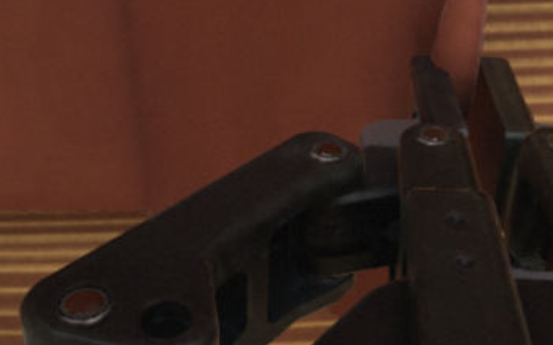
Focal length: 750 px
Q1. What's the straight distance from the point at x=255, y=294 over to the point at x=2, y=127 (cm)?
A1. 17.8

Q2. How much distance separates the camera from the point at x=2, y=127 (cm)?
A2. 26.2

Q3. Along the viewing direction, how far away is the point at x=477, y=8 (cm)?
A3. 15.3

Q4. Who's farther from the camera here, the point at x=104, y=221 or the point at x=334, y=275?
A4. point at x=104, y=221

